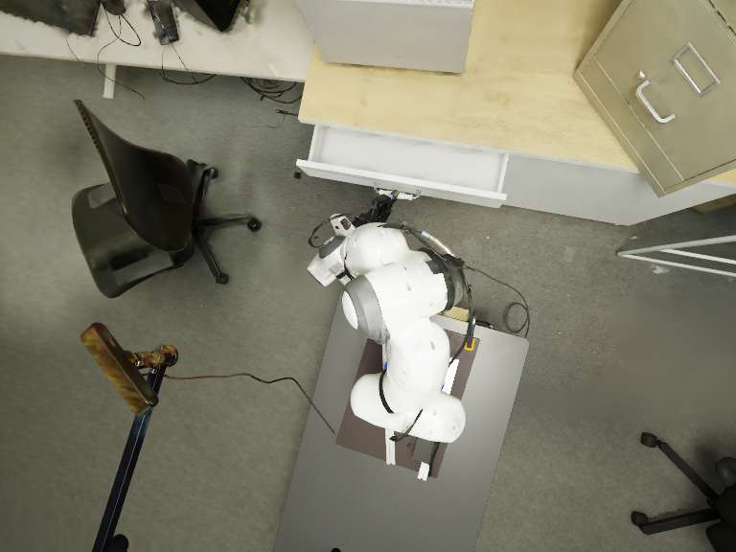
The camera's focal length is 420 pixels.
Q1. Depth-wise, pixel x=724, y=70 or pixel x=521, y=17: which comes first?
A1. Pixel x=724, y=70.

Q2. For pixel x=619, y=62 and pixel x=516, y=71, which is farther from the camera?
A2. Pixel x=516, y=71.

Q3. How far from the camera would you say pixel x=379, y=123 is?
A3. 117 centimeters.

Q4. how far apart the office chair near x=129, y=223 and pixel x=724, y=70
A4. 145 centimeters.

